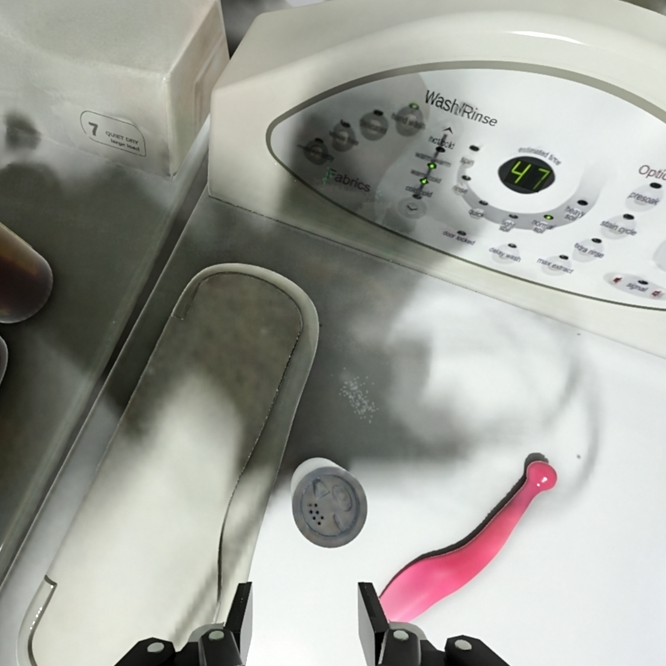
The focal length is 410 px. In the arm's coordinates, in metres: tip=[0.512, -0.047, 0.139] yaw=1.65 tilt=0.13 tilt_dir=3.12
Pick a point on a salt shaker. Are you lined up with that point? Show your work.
Salt shaker: pixel (323, 503)
Going straight down, the gripper lands at: (297, 537)
Error right in the image ≈ 0.012 m
Error up in the image ≈ 0.036 m
Image right, in the arm's axes = (cos(yaw), sin(yaw)) = (cos(1.65), sin(1.65)) = (-0.079, 0.997)
Image up, in the arm's axes = (-sin(yaw), cos(yaw)) = (-0.997, -0.079)
Move = error right · image right + error up · image up = 0.012 · (-0.079, 0.997) + 0.036 · (-0.997, -0.079) = (-0.037, 0.009) m
New position = tip + move = (0.512, -0.047) + (-0.037, 0.009) = (0.475, -0.038) m
Distance to move = √((-0.037)² + 0.009²) = 0.038 m
Lined up (within 0.02 m)? 0.038 ≥ 0.02, so no
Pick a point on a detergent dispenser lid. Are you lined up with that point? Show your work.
Detergent dispenser lid: pixel (168, 553)
Going straight down, the gripper lands at: (297, 537)
Error right in the image ≈ -0.089 m
Error up in the image ≈ -0.005 m
Image right, in the arm's axes = (cos(yaw), sin(yaw)) = (cos(1.65), sin(1.65)) = (-0.079, 0.997)
Image up, in the arm's axes = (-sin(yaw), cos(yaw)) = (-0.997, -0.079)
Move = error right · image right + error up · image up = -0.089 · (-0.079, 0.997) + (-0.005) · (-0.997, -0.079) = (0.012, -0.088) m
New position = tip + move = (0.512, -0.047) + (0.012, -0.088) = (0.524, -0.135) m
Distance to move = √(0.012² + (-0.088)²) = 0.089 m
Lined up (within 0.02 m)? 0.089 ≥ 0.02, so no
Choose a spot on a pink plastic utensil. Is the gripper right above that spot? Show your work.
Pink plastic utensil: pixel (423, 584)
Going straight down, the gripper lands at: (297, 537)
Error right in the image ≈ 0.086 m
Error up in the image ≈ -0.028 m
Image right, in the arm's axes = (cos(yaw), sin(yaw)) = (cos(1.65), sin(1.65)) = (-0.079, 0.997)
Image up, in the arm's axes = (-sin(yaw), cos(yaw)) = (-0.997, -0.079)
Move = error right · image right + error up · image up = 0.086 · (-0.079, 0.997) + (-0.028) · (-0.997, -0.079) = (0.021, 0.088) m
New position = tip + move = (0.512, -0.047) + (0.021, 0.088) = (0.533, 0.041) m
Distance to move = √(0.021² + 0.088²) = 0.090 m
Lined up (within 0.02 m)? 0.090 ≥ 0.02, so no
